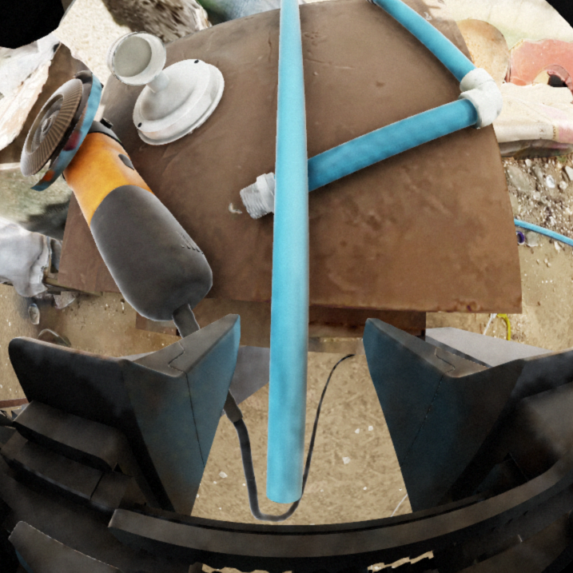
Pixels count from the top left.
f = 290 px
> Would the hand remain short of the black power cord @ (244, 434) following a 2 centimetres forward move along its axis? True or false?
true
> how much sideways and how much vertical for the gripper to target the white lamp holder @ (167, 93)
Roughly is fine. Spell it out.
left by twelve centimetres, then up by fifteen centimetres
> sideways and vertical correction to aim the gripper at the black power cord @ (244, 434)? Roughly is fine. Spell it out.
left by three centimetres, then down by ten centimetres
> With 7 centimetres more along my pointing direction, would I still be short of the white lamp holder @ (167, 93)? True or false?
true
> How far ahead of the fingertips, in the direction they point, is the point at (435, 133)? Roughly is fine. Spell it out.
nine centimetres
> How far to the side of the end effector does the point at (407, 12) lie? Roughly is fine. Spell it out.
right by eleven centimetres
> How far does the TCP still need to travel forward to reach the level of the point at (407, 12)? Roughly is fine. Spell it out.
fourteen centimetres
